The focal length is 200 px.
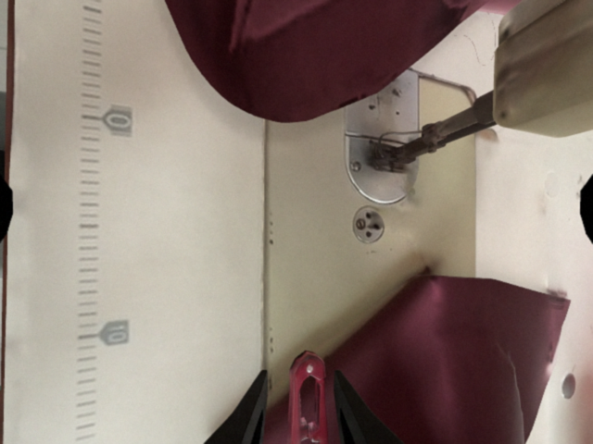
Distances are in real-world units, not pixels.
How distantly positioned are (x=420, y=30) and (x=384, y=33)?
4.1 cm

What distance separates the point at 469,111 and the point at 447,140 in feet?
0.074

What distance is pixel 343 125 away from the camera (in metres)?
0.132

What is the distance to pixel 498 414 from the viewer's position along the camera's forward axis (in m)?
0.137

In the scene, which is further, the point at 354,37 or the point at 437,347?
the point at 437,347

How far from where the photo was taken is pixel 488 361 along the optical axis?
146 millimetres

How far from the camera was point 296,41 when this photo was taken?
89mm

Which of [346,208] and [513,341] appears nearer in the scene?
[346,208]

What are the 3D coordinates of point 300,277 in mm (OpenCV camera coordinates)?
(3, 34, 122)

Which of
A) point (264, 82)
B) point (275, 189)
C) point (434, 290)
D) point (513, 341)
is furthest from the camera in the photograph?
point (513, 341)

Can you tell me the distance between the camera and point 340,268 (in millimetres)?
131

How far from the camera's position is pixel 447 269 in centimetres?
16.0

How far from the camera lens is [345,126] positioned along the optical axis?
0.133 metres

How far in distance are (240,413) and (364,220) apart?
0.378 feet

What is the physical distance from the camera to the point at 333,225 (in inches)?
5.10

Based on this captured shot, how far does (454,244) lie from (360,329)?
0.105m

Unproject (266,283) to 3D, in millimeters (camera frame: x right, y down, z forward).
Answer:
(-17, 35, 116)
